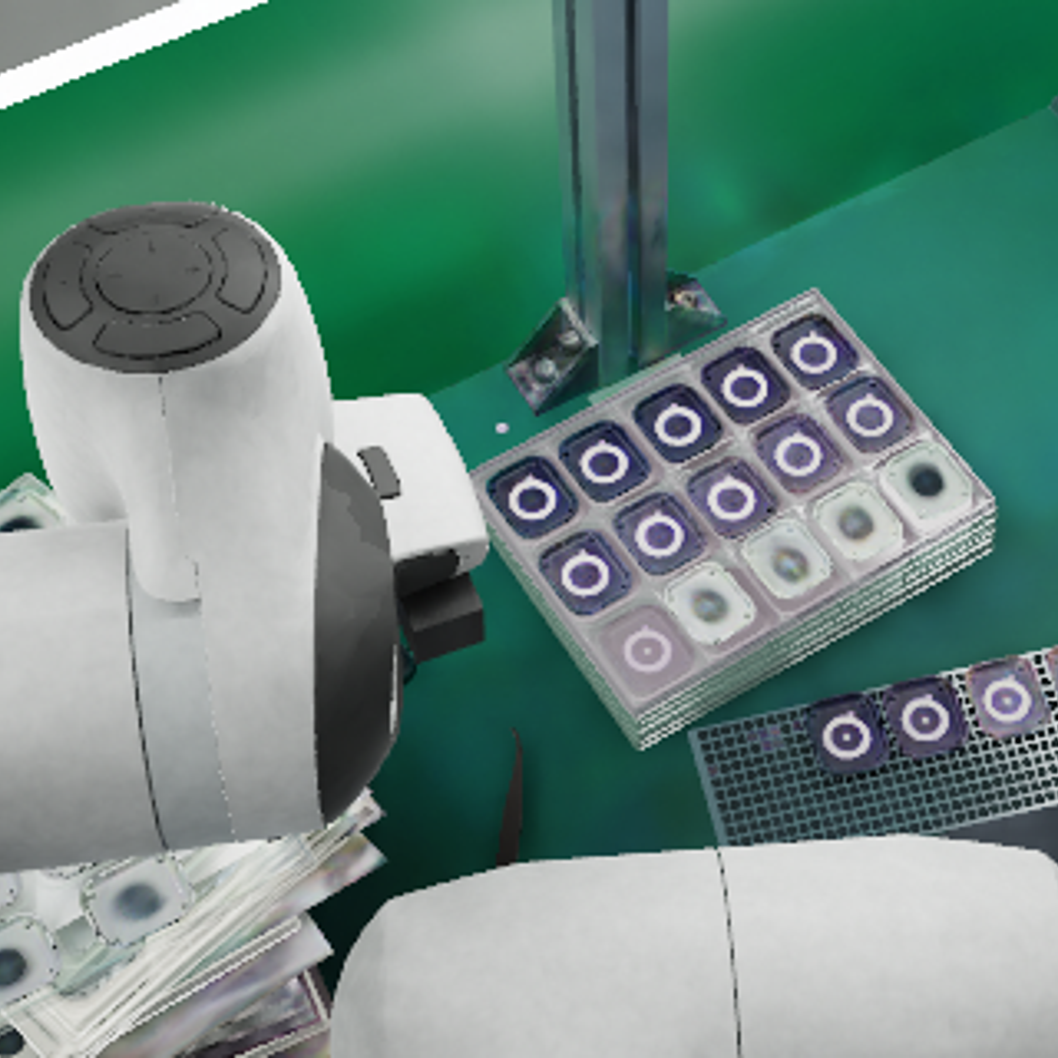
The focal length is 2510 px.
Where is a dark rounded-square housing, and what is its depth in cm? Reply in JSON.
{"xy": [854, 722], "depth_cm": 125.1}
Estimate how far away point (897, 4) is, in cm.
151.8
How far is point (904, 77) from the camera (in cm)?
148.8
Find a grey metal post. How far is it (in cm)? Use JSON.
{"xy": [580, 335], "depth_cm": 132.8}
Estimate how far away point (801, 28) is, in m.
1.505
